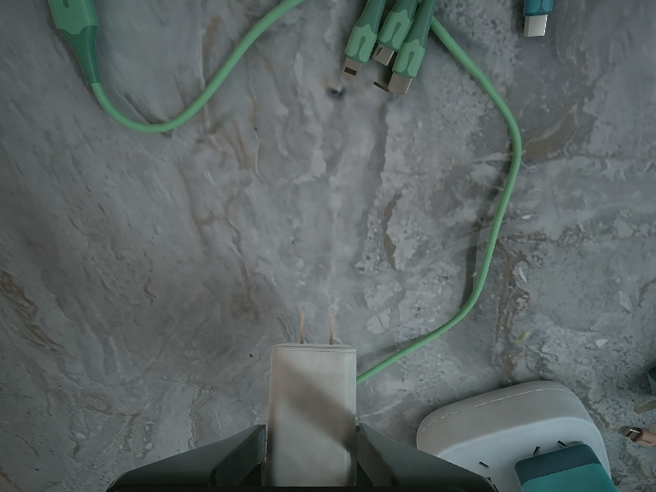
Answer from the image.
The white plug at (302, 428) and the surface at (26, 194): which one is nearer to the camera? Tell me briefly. Looks like the white plug at (302, 428).
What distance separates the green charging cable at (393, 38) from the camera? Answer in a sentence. The camera is 16.9 cm from the green charging cable at (393, 38).
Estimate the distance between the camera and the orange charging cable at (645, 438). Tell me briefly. 27.0 cm from the camera.
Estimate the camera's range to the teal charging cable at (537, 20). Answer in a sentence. That's 16.9 cm.
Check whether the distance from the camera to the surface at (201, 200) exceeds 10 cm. Yes
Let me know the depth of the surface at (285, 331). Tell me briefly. 24.0 cm or so.
